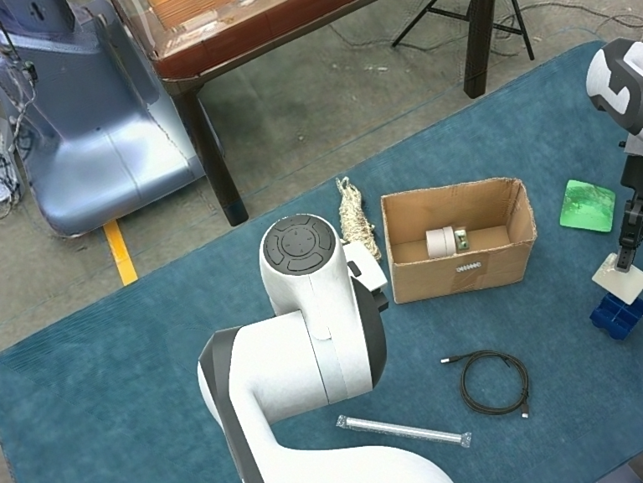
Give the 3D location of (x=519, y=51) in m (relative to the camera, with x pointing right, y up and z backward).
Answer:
(0.707, 0.677, -2.454)

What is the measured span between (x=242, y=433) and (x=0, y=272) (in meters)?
1.98

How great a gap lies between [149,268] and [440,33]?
1.35 metres

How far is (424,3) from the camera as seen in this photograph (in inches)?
102.99

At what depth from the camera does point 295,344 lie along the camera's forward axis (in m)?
0.63

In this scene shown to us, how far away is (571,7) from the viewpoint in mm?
2524

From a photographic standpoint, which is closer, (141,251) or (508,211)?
(508,211)

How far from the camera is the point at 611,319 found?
3.773ft

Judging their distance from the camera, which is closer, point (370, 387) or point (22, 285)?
point (370, 387)

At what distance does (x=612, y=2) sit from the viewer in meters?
2.52

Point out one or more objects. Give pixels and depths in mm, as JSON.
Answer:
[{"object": "cardboard box", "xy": [494, 208], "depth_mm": 1218}, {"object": "white block", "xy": [625, 285], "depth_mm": 1050}, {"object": "green packet", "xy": [596, 215], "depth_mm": 1257}, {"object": "wrapped tube", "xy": [360, 424], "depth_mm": 1125}]

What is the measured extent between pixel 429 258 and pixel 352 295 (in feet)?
2.06

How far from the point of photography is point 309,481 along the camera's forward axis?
0.47 meters

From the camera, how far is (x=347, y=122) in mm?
2389

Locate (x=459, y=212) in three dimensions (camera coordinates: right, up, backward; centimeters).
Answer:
(24.4, 5.1, -121.7)

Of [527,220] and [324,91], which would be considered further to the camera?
[324,91]

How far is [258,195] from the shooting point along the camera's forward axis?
2.29 meters

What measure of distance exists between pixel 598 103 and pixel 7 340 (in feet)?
6.16
